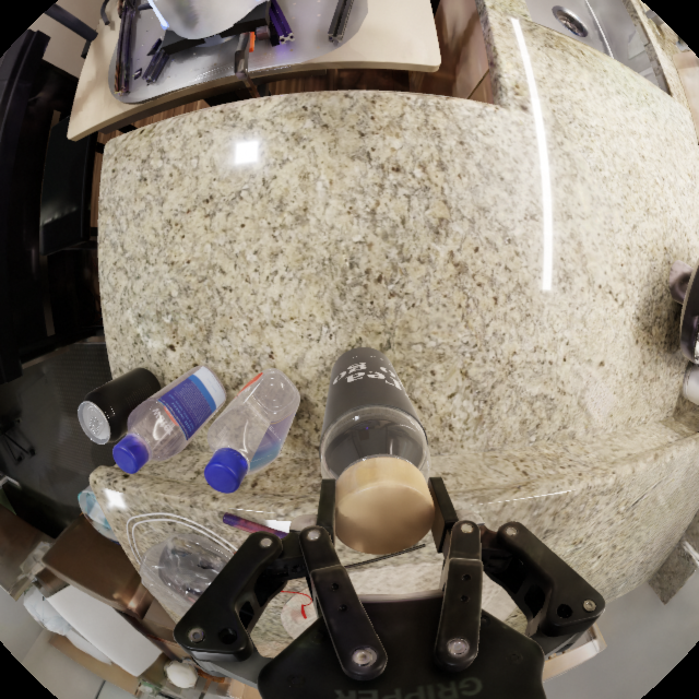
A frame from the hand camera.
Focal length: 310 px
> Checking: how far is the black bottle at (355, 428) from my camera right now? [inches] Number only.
6.6
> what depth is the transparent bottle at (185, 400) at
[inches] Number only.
11.4
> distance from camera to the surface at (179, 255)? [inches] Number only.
13.4
